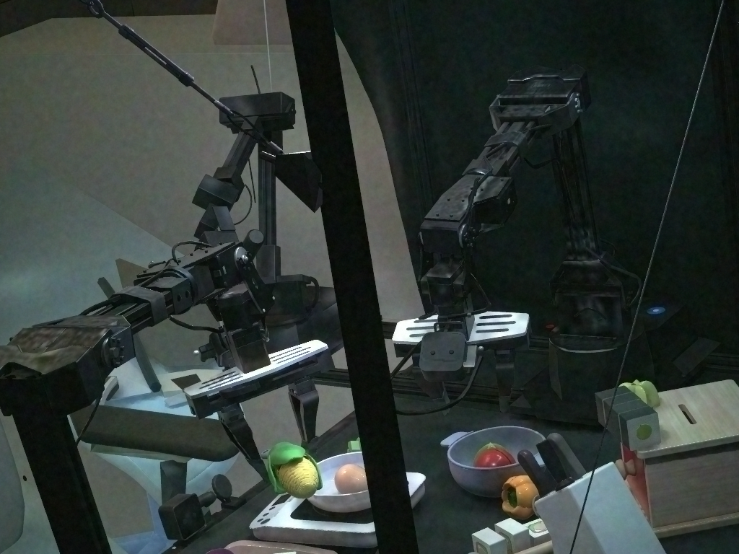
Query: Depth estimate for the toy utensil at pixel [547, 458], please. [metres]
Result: 1.94
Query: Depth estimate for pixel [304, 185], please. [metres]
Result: 1.18
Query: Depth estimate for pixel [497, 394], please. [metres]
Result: 2.49
